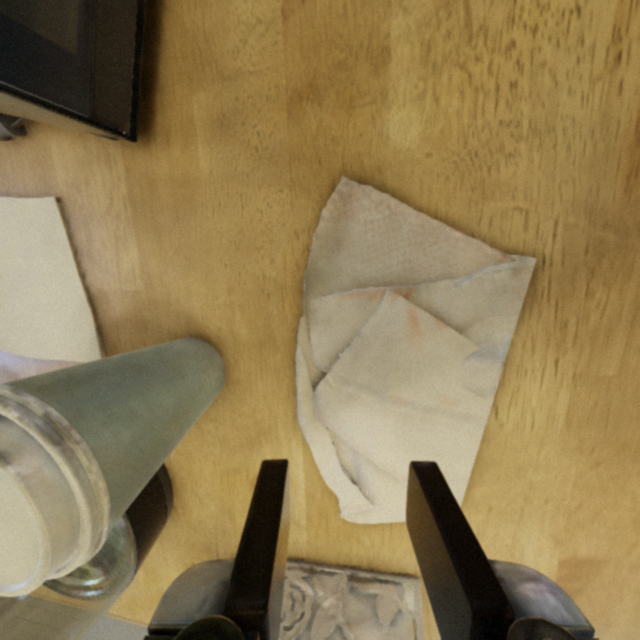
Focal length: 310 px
(1) If the end effector wanted to touch the white towel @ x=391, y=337, how should it shift along each of its own axes, in mm?
Solution: right by 39 / up by 5 / forward by 124
(2) How far across, left or right, is point x=52, y=513 from the jaws, in mm?
Solution: left by 106
(3) What's the image-vertical offset of the napkin holder @ x=331, y=608 from the gripper's line in the wrist camera, in mm?
Solution: down by 209
(4) How far forward is the napkin holder @ x=331, y=608, measured from the fingertips along where the gripper points, in mm?
Solution: 107
(5) How far must the jaws travel forward to reach the level of point x=315, y=189, in mm?
Solution: 149
(6) distance from camera to the green cup @ x=138, y=400, in mm?
Solution: 162
(7) Determine the axial distance between the fingertips and point x=82, y=330. (Unit: mm)
Solution: 186
(8) Along the approach vector, what's the offset from the TCP to point x=52, y=513, in mm?
Solution: 20
